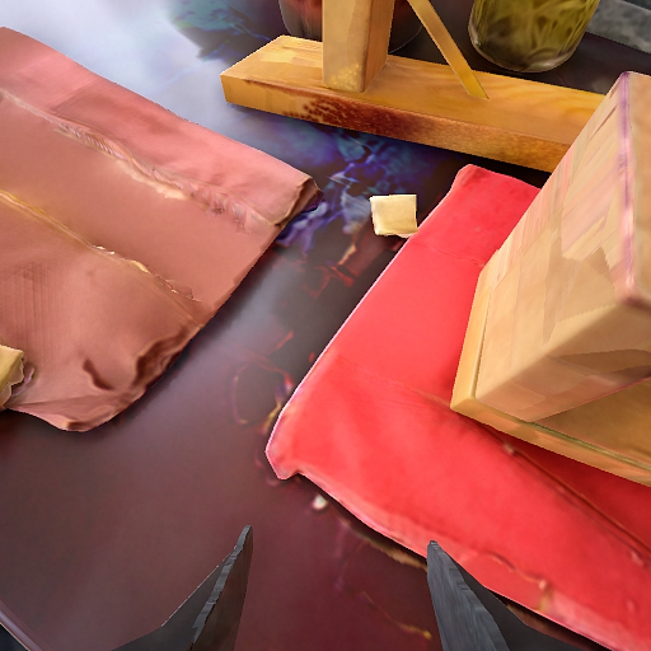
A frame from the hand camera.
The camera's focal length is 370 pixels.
(1) In gripper-forward terms, how far away is the pale yellow chunk at (390, 214) from the tips? Reply in plain English.
Solution: That'd be 87 millimeters.
(2) How far sideways must you move the gripper to be aligned with the pale yellow chunk at (390, 214)? Reply in plain English.
Solution: Should be 27 millimeters to the right.
(3) Are my fingertips within 89 millimeters of the long wooden plank at (354, 99)? (yes/no)
Solution: No
(4) gripper to the point at (153, 426): go left or go right? Reply in plain English.
Solution: Left, judging by the image.
(5) How much distance separates the camera from the point at (129, 329)? Reply in plain English.
Solution: About 129 millimeters from the camera.
